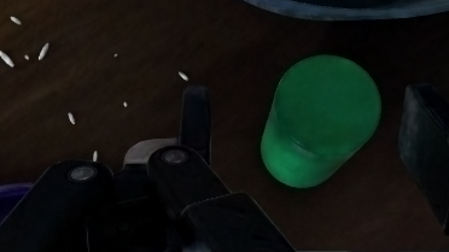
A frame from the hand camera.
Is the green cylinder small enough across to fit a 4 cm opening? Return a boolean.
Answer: true
